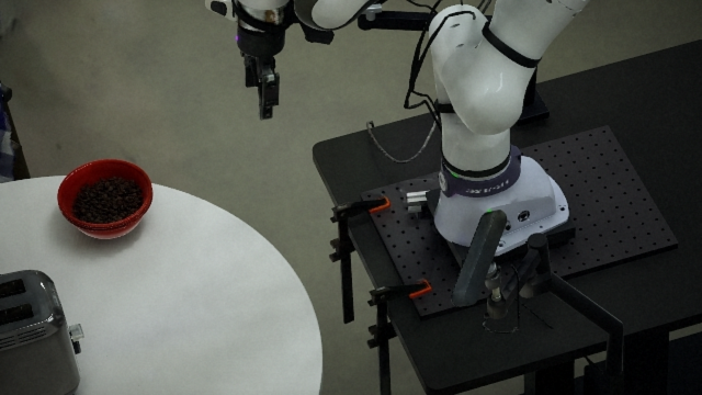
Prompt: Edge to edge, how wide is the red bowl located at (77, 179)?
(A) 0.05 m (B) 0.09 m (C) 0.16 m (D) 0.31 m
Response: (C) 0.16 m

